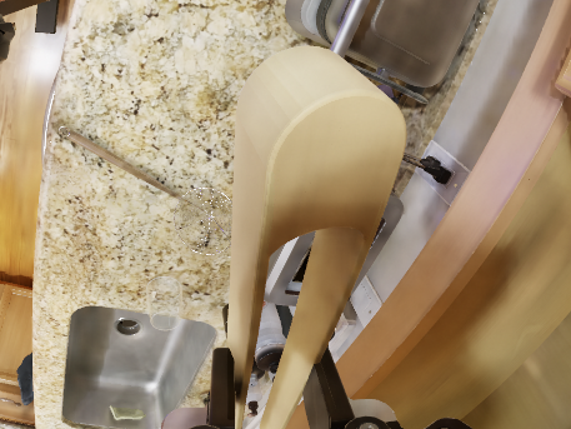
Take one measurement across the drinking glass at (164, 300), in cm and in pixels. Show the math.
Real size ~ 11.9 cm
Opposite edges: (164, 276), (164, 330)
Apparent size = 330 - 276 = 54 px
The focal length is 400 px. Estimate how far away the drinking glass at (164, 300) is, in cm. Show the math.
Distance = focal length * real size / apparent size = 400 * 11.9 / 54 = 88.1 cm
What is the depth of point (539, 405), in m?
0.35
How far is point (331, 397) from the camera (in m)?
0.10
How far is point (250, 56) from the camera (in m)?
0.65
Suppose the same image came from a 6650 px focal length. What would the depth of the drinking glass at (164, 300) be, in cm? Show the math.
Distance = focal length * real size / apparent size = 6650 * 11.9 / 54 = 1465.5 cm
